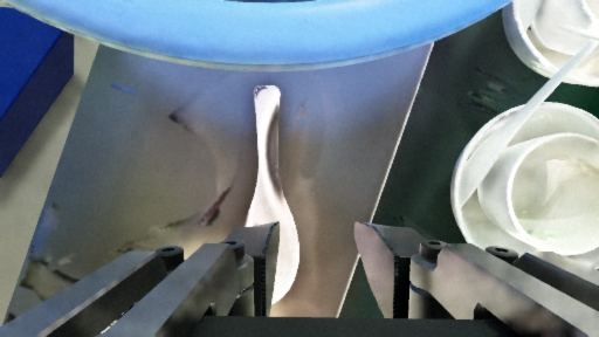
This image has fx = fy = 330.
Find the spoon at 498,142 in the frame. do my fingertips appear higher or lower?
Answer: Lower
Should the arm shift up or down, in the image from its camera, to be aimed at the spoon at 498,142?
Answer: up
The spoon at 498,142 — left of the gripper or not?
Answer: No
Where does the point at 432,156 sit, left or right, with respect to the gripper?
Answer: right
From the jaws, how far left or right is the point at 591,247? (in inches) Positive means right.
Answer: 6.3
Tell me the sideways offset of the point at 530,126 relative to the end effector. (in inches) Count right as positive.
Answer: 6.0
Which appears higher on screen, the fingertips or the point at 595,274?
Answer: The fingertips
